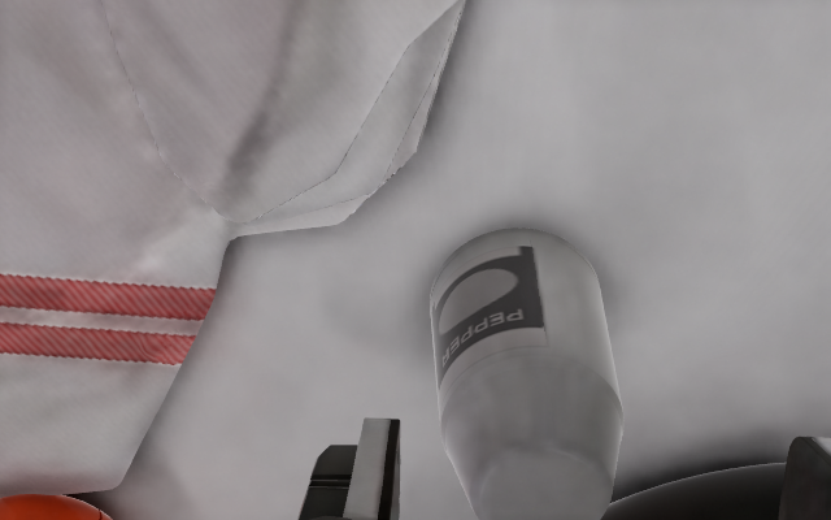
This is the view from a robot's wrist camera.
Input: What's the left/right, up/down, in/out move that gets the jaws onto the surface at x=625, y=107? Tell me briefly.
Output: About 1.6 cm to the right, 6.0 cm up and 5.8 cm forward.
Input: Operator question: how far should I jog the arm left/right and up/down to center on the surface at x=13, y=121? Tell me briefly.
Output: Roughly 12.3 cm to the left and 5.7 cm up.
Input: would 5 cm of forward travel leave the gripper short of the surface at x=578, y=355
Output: No
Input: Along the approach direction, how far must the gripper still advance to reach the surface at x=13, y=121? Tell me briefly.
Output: Close to 5.0 cm.
